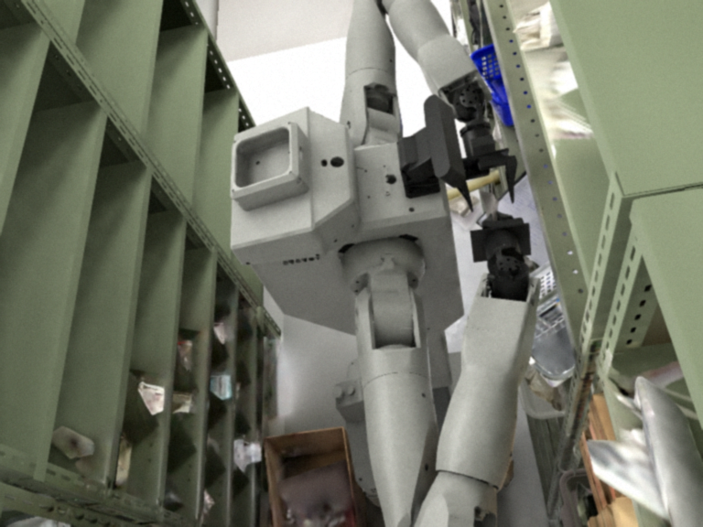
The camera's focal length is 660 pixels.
Need depth of the spot at pixel 602,500 from the camera. Answer in meters.
Answer: roughly 1.143 meters
Say the depth of the spot at pixel 619,164. Answer in meters.
Answer: roughly 0.655 meters
What's the camera depth reading for the spot at pixel 206,156? Answer in meters.
Answer: roughly 2.776 meters
The spot at pixel 405,148 is how far from the camera? Answer in meters.
Answer: roughly 1.124 meters
Distance between the spot at pixel 213,123 and the spot at pixel 619,164 please
Answer in meters.
Answer: roughly 2.428 meters
the depth at the spot at pixel 213,123? Answer in meters.
Answer: roughly 2.866 meters
